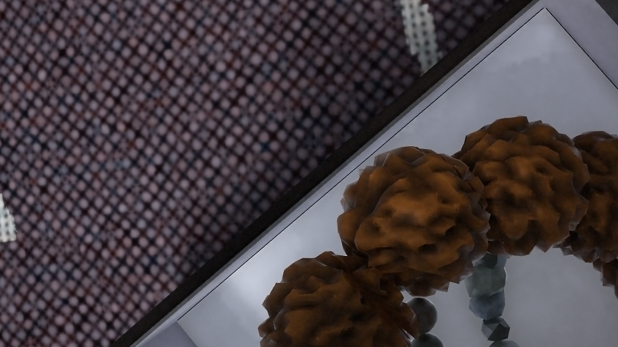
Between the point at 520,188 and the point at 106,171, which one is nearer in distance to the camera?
the point at 520,188

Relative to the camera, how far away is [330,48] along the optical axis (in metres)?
0.183

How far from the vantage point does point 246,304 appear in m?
0.187

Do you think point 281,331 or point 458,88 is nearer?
point 281,331

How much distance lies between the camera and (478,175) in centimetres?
11.1

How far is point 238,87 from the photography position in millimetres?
188

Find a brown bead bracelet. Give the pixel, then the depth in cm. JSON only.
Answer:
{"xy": [484, 190], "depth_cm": 11.1}

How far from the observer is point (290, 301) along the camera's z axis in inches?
4.07

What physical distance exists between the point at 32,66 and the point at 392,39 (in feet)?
0.290

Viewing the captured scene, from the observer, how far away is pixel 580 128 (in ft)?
0.557

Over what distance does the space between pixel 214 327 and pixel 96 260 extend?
0.116 ft

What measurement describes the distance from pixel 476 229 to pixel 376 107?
8.0 centimetres

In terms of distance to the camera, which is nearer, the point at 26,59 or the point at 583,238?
the point at 583,238

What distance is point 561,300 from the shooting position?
0.173 metres

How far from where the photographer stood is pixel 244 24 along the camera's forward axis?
18.6 cm

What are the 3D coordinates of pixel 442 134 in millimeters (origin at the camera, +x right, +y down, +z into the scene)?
(29, -8, 175)

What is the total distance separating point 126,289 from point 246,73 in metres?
0.061

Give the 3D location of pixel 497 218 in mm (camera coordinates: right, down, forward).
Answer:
(26, 6, 111)
